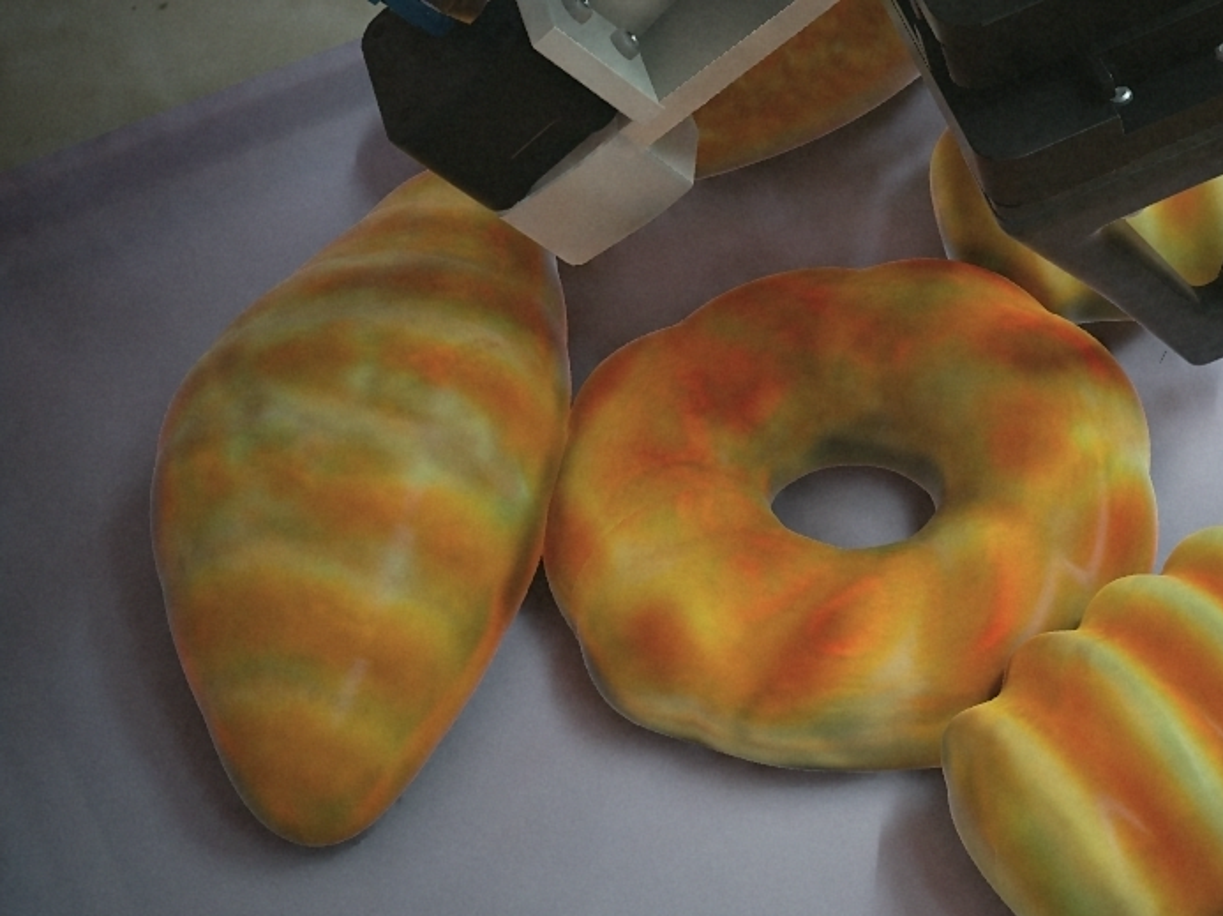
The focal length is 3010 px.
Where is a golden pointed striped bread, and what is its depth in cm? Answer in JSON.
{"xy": [367, 583], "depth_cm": 48.3}
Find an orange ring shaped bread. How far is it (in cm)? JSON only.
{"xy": [1054, 473], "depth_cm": 50.4}
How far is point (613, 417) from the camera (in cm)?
51.8
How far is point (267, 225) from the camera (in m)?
0.583
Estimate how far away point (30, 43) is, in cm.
62.8
